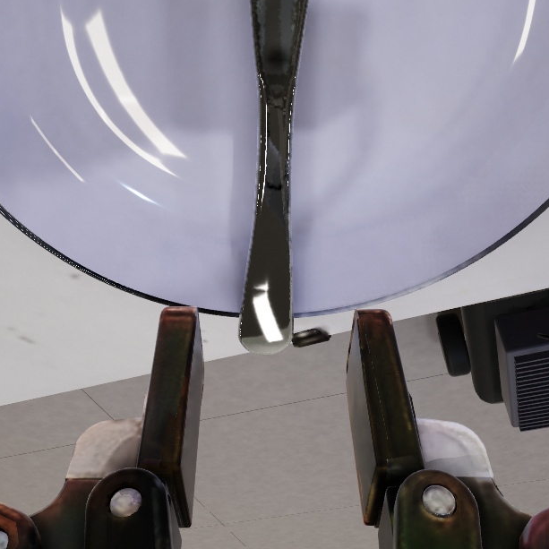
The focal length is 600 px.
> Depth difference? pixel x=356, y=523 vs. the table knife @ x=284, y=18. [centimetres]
169.6 centimeters
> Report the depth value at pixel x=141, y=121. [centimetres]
18.1 centimeters
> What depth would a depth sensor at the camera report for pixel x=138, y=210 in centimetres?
20.0 centimeters
